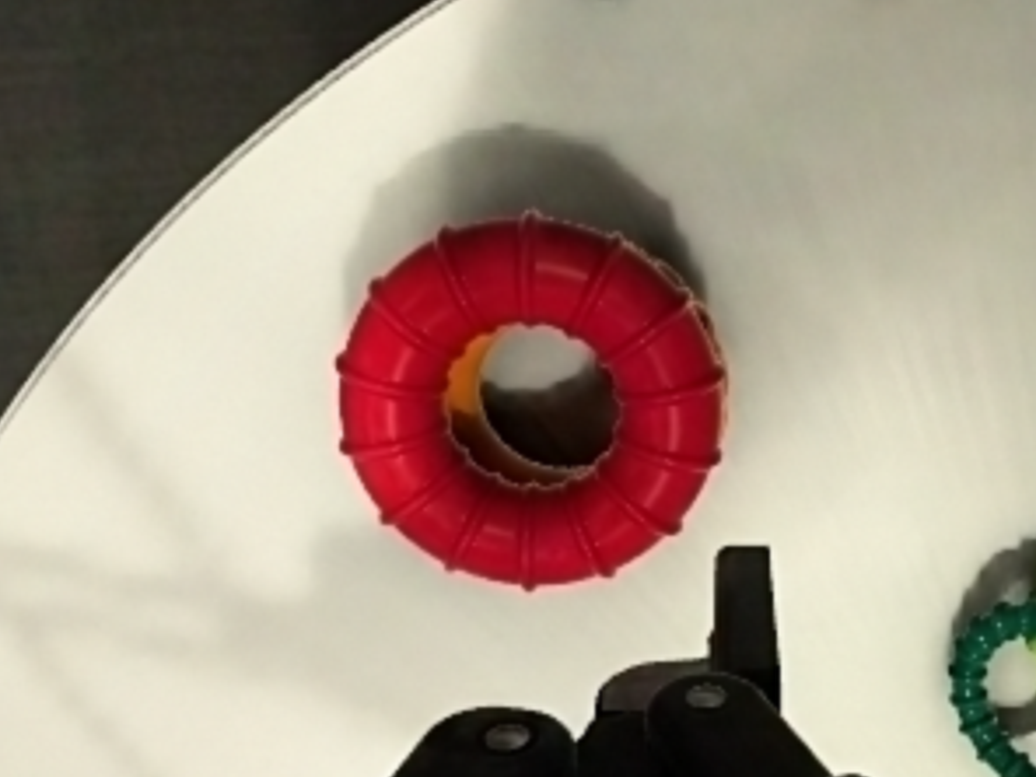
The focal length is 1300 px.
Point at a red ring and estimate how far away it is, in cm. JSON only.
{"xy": [642, 484], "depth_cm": 31.4}
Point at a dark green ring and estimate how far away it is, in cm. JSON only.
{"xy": [971, 652], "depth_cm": 37.0}
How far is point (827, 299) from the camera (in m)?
0.350
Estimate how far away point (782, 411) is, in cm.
36.0
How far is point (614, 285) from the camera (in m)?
0.298
